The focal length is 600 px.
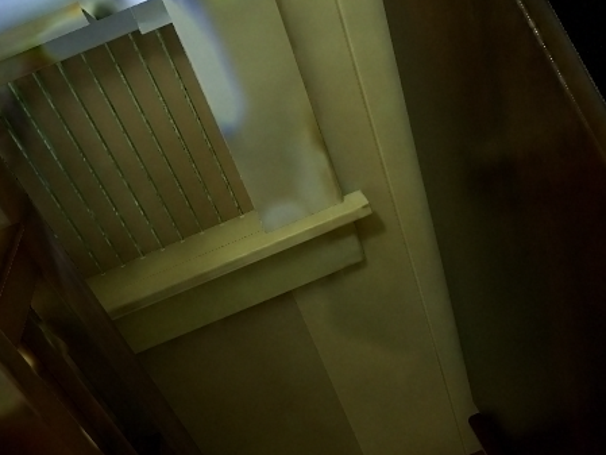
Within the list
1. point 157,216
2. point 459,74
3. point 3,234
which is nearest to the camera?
point 459,74

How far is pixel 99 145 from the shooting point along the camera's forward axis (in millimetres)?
800

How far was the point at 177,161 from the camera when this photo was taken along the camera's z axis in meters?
0.839

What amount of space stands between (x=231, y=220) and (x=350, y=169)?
0.197 metres

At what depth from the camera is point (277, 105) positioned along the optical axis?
2.472 ft

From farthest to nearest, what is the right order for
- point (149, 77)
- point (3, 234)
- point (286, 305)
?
point (286, 305) > point (149, 77) > point (3, 234)

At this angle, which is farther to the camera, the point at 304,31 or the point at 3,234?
the point at 304,31

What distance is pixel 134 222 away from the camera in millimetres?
873

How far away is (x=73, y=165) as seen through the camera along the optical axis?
0.807 metres

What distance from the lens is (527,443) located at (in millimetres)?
891

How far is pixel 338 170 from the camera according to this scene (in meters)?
0.842

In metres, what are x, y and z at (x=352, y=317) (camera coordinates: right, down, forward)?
(0.080, 0.146, 0.993)

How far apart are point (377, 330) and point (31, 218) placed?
57.8cm

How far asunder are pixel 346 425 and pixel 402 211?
0.453 metres

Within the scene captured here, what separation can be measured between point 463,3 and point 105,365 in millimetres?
585

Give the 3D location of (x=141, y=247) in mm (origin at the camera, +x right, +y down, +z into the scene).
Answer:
(-243, 30, 898)

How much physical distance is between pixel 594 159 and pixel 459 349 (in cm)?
73.6

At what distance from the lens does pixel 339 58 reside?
2.484ft

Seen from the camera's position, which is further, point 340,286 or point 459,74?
point 340,286

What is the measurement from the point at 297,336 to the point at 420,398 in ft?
0.998

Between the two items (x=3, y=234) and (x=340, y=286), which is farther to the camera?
(x=340, y=286)

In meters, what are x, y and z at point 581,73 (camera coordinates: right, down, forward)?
(0.185, -0.103, 0.406)

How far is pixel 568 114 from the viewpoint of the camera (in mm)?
414
